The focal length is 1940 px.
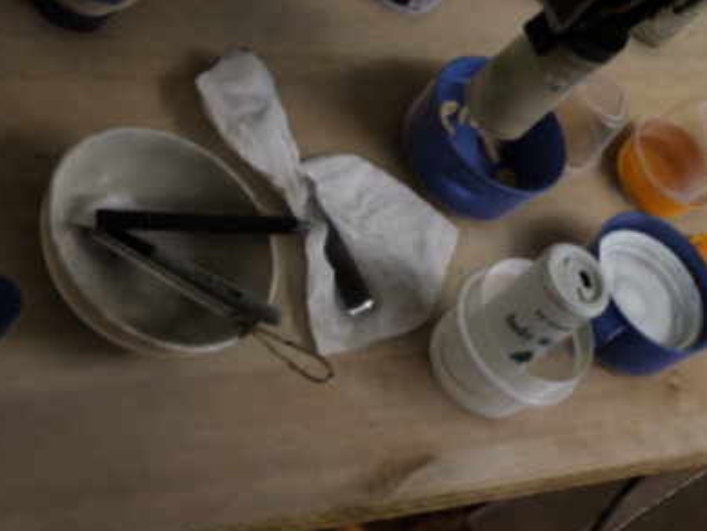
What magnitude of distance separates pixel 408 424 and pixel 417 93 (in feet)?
0.861

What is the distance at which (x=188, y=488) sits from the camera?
3.505 ft

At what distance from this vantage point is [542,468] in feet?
4.010

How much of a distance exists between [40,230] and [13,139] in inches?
2.36

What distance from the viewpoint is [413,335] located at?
1.217 metres

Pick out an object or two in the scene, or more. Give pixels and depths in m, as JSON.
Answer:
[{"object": "white napkin", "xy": [408, 235], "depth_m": 1.255}, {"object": "white container", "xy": [518, 308], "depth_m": 1.160}, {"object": "clear cup", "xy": [693, 151], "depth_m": 1.353}]

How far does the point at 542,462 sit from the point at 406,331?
12.2 cm

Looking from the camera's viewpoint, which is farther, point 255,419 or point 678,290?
point 678,290

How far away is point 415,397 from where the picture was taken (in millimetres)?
1193

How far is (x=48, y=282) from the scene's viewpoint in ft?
3.557

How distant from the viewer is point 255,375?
1.133m

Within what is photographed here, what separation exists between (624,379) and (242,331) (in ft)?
1.104

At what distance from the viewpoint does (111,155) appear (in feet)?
3.634

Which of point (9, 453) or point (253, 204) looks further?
point (253, 204)

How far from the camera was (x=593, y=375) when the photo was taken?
1.289 m

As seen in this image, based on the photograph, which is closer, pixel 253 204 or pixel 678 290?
pixel 253 204

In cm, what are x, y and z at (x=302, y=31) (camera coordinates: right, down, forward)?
(-3.4, -15.6, 129.8)

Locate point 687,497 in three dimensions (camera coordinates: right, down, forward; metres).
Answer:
(0.336, 0.233, 1.957)
